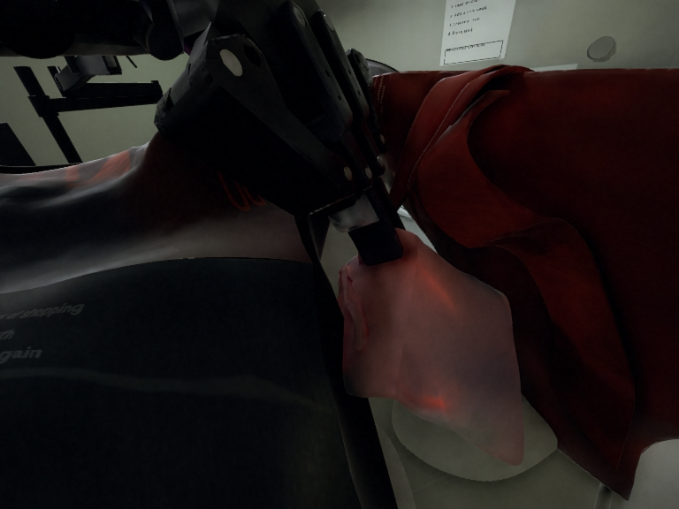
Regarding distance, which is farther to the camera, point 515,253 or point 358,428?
point 515,253

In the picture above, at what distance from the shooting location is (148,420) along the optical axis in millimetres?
72

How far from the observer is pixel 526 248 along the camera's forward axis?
13.4cm

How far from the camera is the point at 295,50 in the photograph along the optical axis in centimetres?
9.1

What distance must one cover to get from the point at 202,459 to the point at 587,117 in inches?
7.07

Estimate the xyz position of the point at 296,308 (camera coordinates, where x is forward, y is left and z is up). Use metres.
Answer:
(0.094, 0.015, -0.019)

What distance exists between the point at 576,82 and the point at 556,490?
0.272 m

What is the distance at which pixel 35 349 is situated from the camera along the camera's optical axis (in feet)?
0.253

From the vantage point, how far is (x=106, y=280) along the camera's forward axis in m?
0.089

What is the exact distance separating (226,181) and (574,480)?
332 mm

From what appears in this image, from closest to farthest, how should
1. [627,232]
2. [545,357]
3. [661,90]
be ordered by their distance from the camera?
[661,90] < [627,232] < [545,357]

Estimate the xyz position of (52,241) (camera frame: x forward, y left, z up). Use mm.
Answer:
(124, 131, 6)

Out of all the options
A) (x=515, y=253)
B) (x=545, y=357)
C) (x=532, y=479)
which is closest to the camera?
(x=515, y=253)

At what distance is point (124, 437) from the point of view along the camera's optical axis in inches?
2.79

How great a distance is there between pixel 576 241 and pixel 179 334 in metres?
0.164

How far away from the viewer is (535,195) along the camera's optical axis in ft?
0.453

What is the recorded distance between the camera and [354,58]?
13.8 cm

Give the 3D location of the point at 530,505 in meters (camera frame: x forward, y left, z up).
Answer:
(0.197, -0.139, -0.183)

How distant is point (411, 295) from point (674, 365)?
129 millimetres

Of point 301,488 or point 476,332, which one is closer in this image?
point 301,488

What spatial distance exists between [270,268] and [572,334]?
162 millimetres

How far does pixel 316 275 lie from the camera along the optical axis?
0.133 meters

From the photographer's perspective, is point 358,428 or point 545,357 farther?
point 545,357
